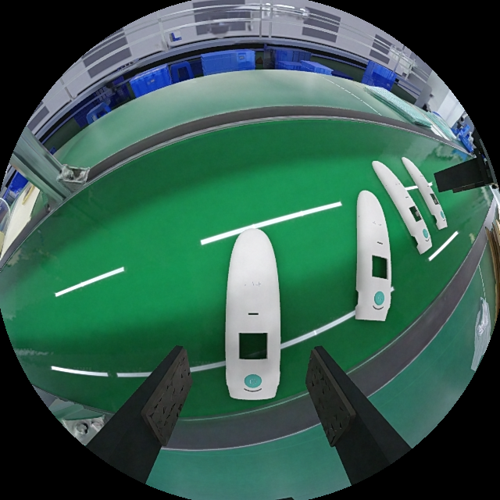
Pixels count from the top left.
1. Could you tell me how far to the left or right the aluminium post located at x=58, y=198 is from the fingers?
31.1cm left, approximately.
2. Could you tell me how far to the left or right pixel x=108, y=374 is from the fingers?
13.7cm left, approximately.
3. Could you tell me how far to the left or right pixel x=82, y=205 is from the fingers?
23.5cm left, approximately.
4. Could you tell me how far to the left or right pixel x=140, y=376 is from the fingers?
9.5cm left, approximately.
5. Are you pointing at the white thermometer shell located at x=249, y=246 closely enough that the miss is under 4cm? Write 1 for yes and 0 for no.
0
6. Distance the end effector must still advance to draw level with the aluminium post located at x=58, y=198?
The aluminium post located at x=58, y=198: 8.3cm.
7. How far to go forward till I'm level with the white thermometer shell located at x=249, y=246?
Estimated 6.0cm.
